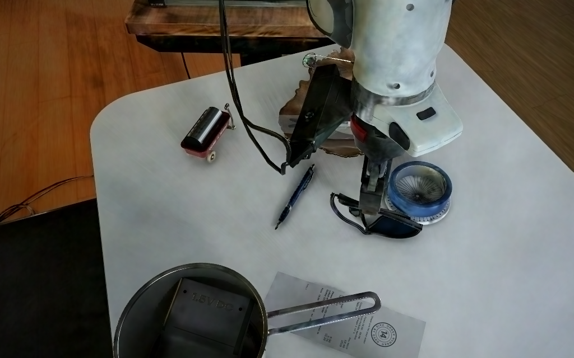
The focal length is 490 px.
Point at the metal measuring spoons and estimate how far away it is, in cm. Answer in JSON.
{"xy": [310, 61], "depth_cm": 93.3}
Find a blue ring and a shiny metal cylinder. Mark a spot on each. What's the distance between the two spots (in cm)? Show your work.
Blue ring: pixel (445, 183), depth ~ 75.5 cm
Shiny metal cylinder: pixel (203, 131), depth ~ 82.1 cm
Difference across the image ~ 39.7 cm
Depth difference = 82.1 - 75.5 = 6.6 cm
Distance = sqrt(difference across the image**2 + depth difference**2) = sqrt(39.7**2 + 6.6**2) = 40.2 cm
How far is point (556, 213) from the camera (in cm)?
75.2
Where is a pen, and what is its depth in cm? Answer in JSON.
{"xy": [293, 198], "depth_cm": 77.7}
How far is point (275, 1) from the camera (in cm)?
112.1
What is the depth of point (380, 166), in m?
0.588
